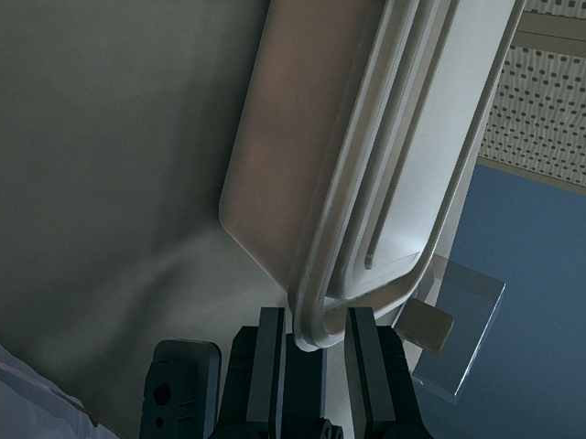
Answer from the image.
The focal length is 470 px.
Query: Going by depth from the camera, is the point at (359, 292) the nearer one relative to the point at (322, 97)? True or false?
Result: False.
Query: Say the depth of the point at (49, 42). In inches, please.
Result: 4.2
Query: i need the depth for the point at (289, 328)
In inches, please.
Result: 10.6
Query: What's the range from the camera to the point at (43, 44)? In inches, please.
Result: 4.1
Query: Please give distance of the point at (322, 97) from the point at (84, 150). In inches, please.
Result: 2.6
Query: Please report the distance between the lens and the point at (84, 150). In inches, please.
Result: 4.8
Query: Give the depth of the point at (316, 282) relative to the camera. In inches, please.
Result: 5.1
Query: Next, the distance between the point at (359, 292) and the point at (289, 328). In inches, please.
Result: 4.5
